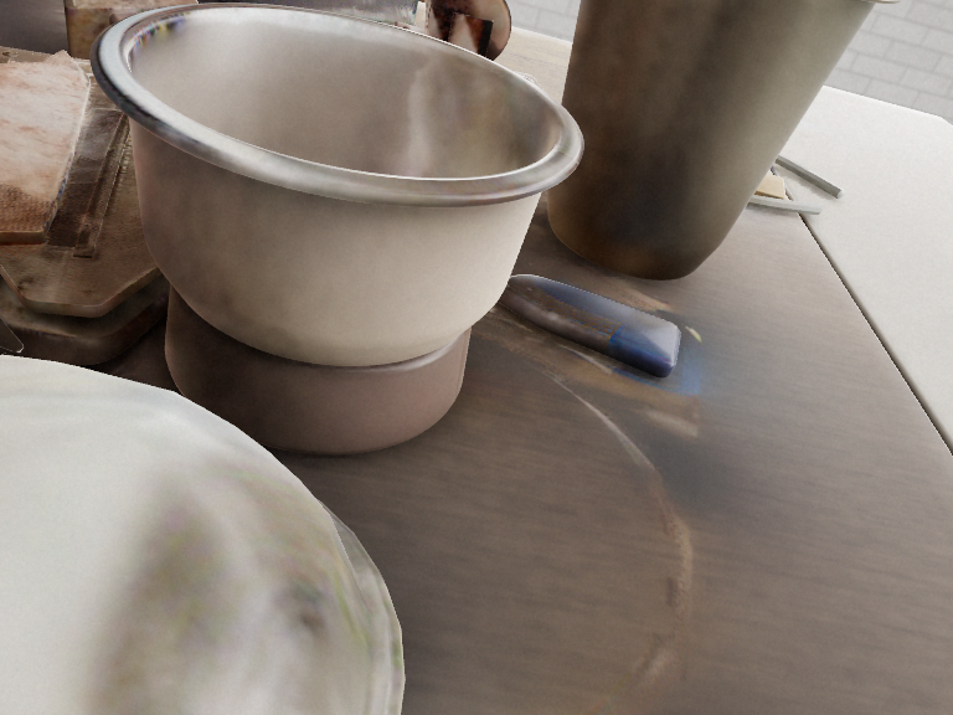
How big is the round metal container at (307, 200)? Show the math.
Physical size ≈ 14.7 cm
Edges: (183, 394), (378, 22)
Apparent size = √((378 − 183)² + (394 − 22)²) = 420 px
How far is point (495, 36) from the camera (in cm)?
40.2
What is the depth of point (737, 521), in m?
0.257
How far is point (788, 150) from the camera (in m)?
0.628
